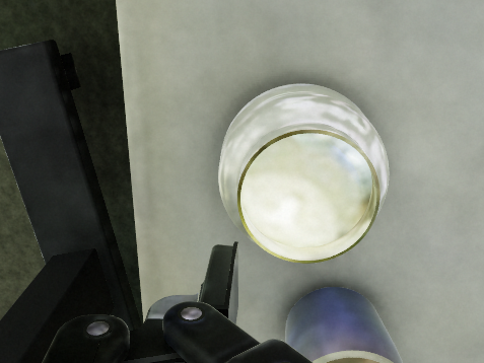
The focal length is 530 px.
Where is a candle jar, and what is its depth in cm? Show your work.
Location: (273, 189)
Edge pixels: (230, 123), (374, 219)
Size in pixels = √((374 - 230)² + (219 - 123)²) = 173 px
Physical size ≈ 7.7 cm
Distance from the camera = focal length · physical size / size in pixels = 530 · 7.7 / 173 = 23.6 cm
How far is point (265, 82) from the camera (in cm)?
26.8
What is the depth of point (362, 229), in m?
0.23
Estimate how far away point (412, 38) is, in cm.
25.9
